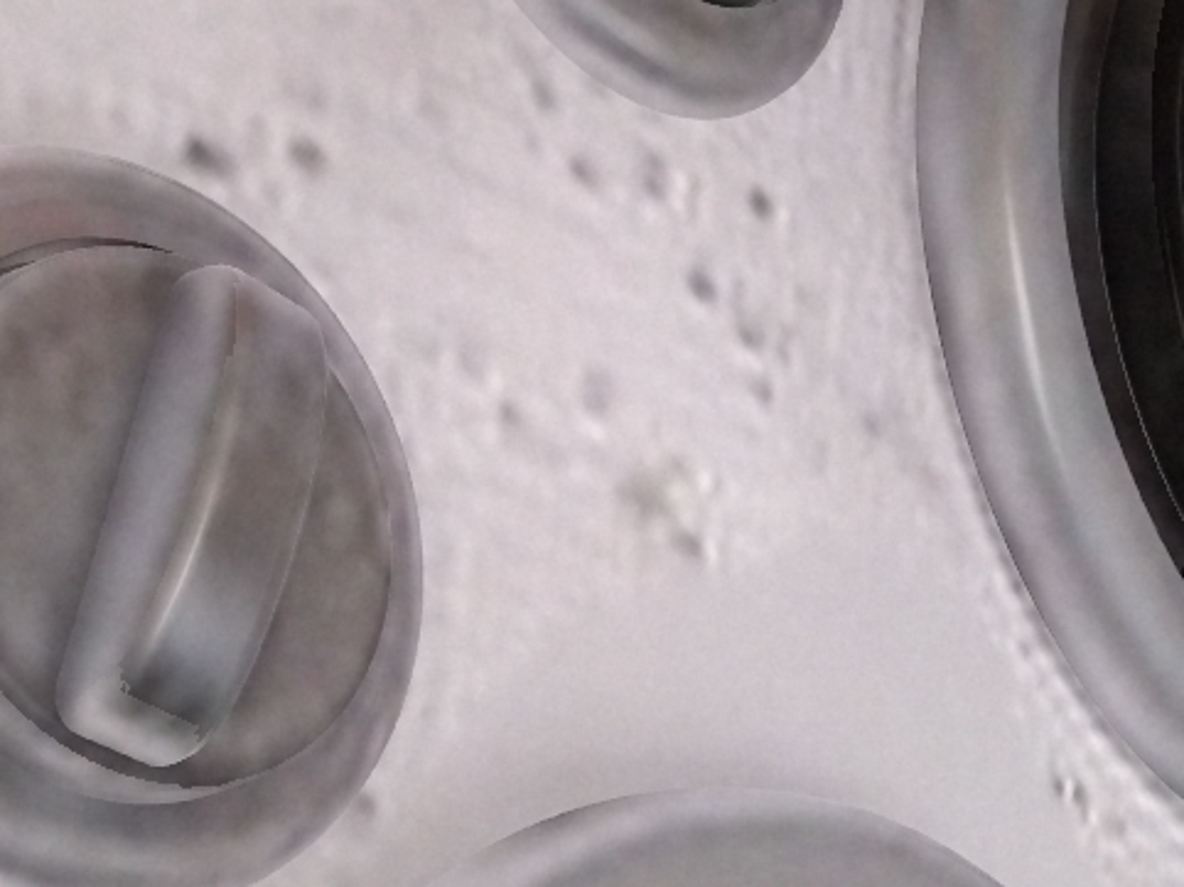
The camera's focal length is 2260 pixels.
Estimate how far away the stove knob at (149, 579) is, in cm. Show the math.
Real size ≈ 3.7 cm
Endpoints: (42, 258), (219, 790)
Size in the image = sqrt((219 - 42)^2 + (790 - 258)^2) = 561 px
Depth = focal length * real size / size in the image = 2260 * 3.7 / 561 = 14.9 cm
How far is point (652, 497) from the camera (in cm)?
20.0
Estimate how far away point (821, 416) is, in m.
0.219
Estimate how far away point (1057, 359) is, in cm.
23.0
